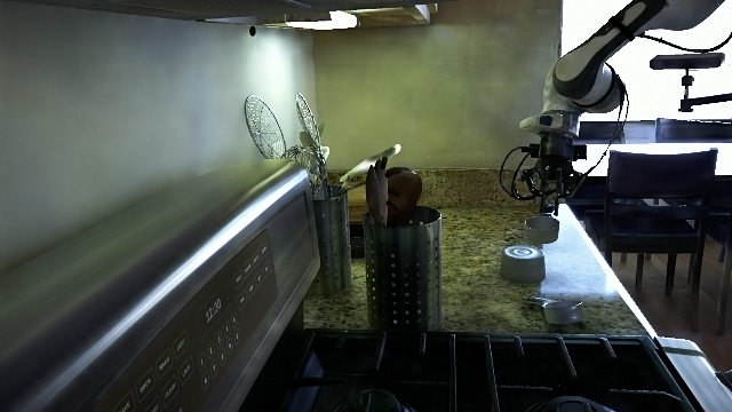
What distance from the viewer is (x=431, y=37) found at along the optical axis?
1.500 m

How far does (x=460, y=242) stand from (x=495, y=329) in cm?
41.2

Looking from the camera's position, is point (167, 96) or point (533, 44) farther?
point (533, 44)

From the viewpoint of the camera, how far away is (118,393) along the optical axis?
1.142 feet

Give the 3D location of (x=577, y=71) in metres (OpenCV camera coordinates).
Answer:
(0.428, -0.273, 1.196)

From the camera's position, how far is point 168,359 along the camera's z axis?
409 mm

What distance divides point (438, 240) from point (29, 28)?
588 millimetres

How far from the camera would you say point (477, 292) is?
1.051 m

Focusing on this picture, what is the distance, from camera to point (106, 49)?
2.011ft

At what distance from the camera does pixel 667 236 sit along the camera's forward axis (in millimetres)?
2668

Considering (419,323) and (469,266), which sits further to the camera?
(469,266)

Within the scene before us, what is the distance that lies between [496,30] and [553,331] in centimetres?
85.0

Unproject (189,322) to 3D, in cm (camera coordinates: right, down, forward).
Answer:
(-13.3, 8.7, 44.2)

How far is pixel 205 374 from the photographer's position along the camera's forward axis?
0.463 m

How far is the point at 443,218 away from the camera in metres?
1.494

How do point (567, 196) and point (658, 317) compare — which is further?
point (658, 317)

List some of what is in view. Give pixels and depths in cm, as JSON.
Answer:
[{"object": "chair", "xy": [625, 227], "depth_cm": 281.3}, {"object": "silver utensil holder", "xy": [398, 288], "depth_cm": 87.2}, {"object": "serving spoon", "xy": [392, 151], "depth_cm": 105.1}, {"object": "large steel measuring cup", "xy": [527, 268], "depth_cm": 107.0}]

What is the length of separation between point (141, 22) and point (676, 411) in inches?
30.26
